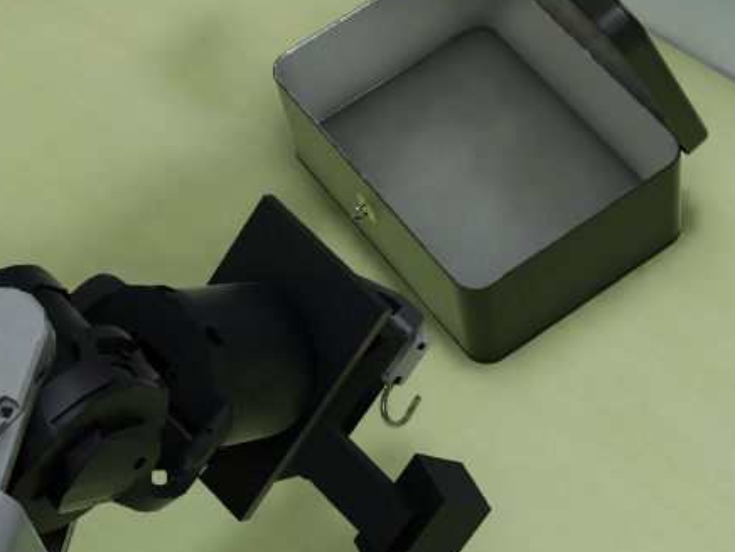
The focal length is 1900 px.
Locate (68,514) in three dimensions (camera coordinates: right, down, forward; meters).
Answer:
(-0.093, 0.074, 0.598)

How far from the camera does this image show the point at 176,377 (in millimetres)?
633

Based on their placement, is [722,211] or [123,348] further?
[722,211]

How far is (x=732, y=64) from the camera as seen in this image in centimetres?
94.4

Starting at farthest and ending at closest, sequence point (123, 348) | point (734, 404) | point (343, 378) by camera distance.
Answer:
point (734, 404)
point (343, 378)
point (123, 348)

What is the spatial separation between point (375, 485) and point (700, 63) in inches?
15.35

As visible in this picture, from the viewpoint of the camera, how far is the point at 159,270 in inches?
36.83

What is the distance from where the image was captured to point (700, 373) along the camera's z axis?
0.864 m

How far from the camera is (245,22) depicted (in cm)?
101.3

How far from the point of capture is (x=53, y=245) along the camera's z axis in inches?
37.50

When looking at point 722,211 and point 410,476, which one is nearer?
point 410,476

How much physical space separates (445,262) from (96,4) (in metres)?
0.262

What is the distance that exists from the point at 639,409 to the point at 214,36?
31.6 centimetres

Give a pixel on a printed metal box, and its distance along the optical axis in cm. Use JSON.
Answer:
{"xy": [450, 156], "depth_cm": 94.5}

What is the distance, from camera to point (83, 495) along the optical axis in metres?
0.578

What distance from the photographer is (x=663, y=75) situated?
2.583ft

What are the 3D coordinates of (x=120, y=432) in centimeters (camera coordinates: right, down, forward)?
(-7.4, 4.7, 57.5)

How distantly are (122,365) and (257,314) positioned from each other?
8.5cm

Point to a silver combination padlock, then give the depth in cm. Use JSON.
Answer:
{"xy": [402, 365], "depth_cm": 76.6}
